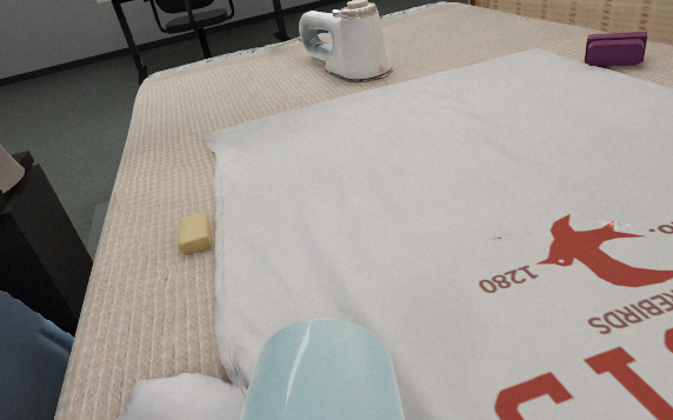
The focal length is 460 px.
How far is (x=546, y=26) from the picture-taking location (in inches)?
30.04

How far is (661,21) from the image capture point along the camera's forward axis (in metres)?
0.724

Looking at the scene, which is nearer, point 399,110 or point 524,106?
point 524,106

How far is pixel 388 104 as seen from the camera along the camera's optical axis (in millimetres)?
583

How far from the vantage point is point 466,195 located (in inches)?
15.14

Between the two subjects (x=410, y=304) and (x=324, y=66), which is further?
(x=324, y=66)

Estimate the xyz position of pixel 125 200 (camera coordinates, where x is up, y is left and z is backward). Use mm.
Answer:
(11, 226, -481)

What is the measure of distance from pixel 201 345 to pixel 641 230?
0.983ft

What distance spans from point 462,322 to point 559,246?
96 millimetres

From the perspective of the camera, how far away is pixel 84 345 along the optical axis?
0.311m

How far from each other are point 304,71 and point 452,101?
1.057 feet

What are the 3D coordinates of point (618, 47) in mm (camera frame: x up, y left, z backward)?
(193, -330, -553)

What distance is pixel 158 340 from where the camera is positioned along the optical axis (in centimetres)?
30.3

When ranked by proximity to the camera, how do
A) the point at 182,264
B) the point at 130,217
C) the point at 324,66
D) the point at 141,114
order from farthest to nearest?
the point at 324,66 > the point at 141,114 > the point at 130,217 > the point at 182,264

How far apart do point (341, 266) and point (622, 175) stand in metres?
0.235

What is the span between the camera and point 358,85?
67.7cm

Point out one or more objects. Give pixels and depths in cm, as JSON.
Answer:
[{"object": "purple toy block", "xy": [625, 44], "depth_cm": 54.9}, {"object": "yellow block", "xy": [195, 225], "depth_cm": 39.2}, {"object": "white iron", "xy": [354, 32], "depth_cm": 65.1}]

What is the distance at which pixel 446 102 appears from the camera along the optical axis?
55.4cm
